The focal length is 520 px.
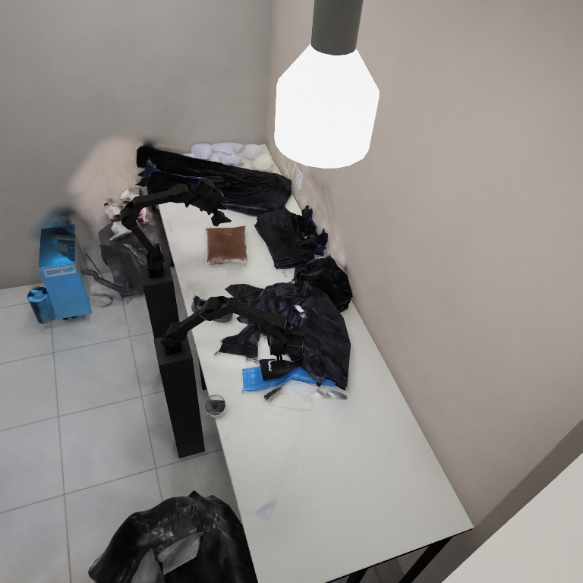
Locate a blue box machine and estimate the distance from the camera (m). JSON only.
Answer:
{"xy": [75, 297], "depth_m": 3.103}

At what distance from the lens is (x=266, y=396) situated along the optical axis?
2026 millimetres

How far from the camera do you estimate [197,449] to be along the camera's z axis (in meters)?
2.75

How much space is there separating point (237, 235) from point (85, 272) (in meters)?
1.10

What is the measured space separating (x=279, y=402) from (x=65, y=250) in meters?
1.71

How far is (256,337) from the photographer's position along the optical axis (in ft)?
7.30

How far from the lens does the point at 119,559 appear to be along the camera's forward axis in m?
2.02

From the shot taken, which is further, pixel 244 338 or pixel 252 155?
pixel 252 155

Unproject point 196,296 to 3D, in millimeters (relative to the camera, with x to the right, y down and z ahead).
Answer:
(-419, 22, 2290)

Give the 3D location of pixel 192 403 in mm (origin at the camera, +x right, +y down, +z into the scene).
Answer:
(-462, 522, 2407)

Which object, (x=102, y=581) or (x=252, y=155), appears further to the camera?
(x=252, y=155)

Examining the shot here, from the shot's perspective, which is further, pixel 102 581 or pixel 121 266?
pixel 121 266

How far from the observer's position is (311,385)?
2.09 m

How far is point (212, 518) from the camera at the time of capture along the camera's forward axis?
2063mm

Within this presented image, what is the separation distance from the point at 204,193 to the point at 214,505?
1324 millimetres

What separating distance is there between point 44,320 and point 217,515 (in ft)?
5.69

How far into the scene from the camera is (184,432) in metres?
2.57

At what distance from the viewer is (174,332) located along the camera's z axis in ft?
6.70
